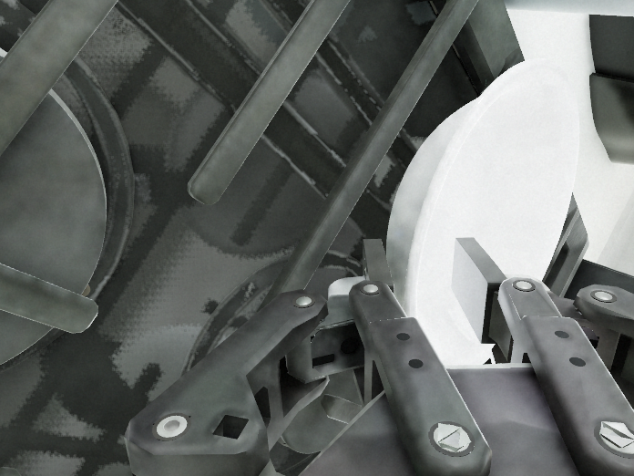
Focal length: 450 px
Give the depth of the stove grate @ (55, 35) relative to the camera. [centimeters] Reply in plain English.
The range from the camera to the stove grate @ (55, 35) is 10.2 cm.
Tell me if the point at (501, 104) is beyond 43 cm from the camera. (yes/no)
No
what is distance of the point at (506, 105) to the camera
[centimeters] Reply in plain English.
The point at (506, 105) sits 19.2 cm from the camera.
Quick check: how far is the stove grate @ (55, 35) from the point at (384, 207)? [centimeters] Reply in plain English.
As the crow flies, the stove grate @ (55, 35) to the point at (384, 207) is 18.4 cm.
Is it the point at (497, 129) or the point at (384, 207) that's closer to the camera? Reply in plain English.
Of the point at (497, 129) and the point at (384, 207), the lower depth value goes to the point at (497, 129).
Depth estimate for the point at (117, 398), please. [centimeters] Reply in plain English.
The scene depth at the point at (117, 398) is 20.5 cm.
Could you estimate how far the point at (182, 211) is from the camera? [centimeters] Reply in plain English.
The range from the camera to the point at (182, 211) is 20.1 cm.
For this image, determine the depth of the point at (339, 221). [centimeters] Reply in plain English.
Along the camera's viewing axis, the point at (339, 221) is 17.2 cm out.
